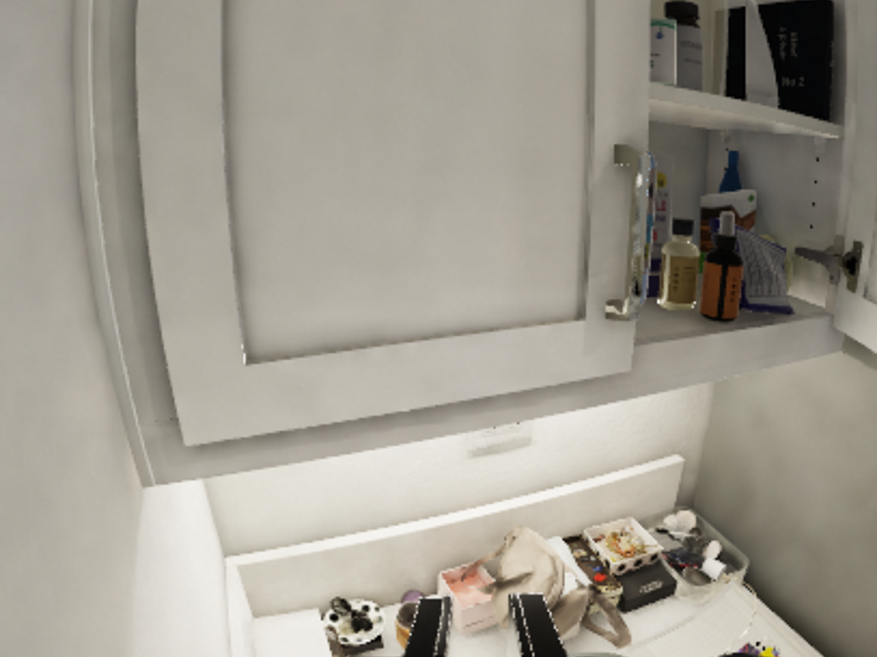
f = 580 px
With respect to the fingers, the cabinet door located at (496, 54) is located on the right.
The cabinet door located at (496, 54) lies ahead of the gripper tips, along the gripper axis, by 247 mm.
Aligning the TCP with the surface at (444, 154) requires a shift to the left.
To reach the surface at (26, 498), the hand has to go left.
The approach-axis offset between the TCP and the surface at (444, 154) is 267 mm.
